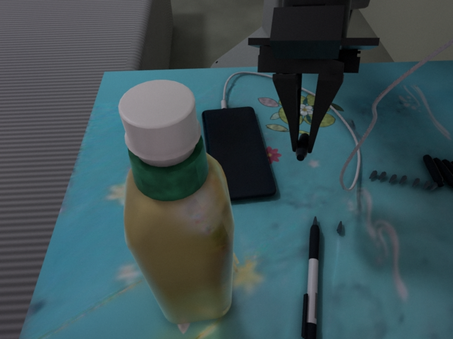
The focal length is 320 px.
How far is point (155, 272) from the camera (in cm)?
21.2
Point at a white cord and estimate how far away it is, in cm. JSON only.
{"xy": [370, 128], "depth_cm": 32.1}
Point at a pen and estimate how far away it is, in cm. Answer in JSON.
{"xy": [310, 304], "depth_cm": 32.2}
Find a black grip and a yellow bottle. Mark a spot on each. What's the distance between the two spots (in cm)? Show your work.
Black grip: at (439, 180), depth ≈ 42.1 cm
Yellow bottle: at (182, 256), depth ≈ 19.9 cm
Difference in the image plane ≈ 30.5 cm
Depth difference = 42.1 - 19.9 = 22.2 cm
Distance = sqrt(difference in the image plane^2 + depth difference^2) = sqrt(30.5^2 + 22.2^2) = 37.7 cm
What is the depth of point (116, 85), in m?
0.565
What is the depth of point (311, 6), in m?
0.197
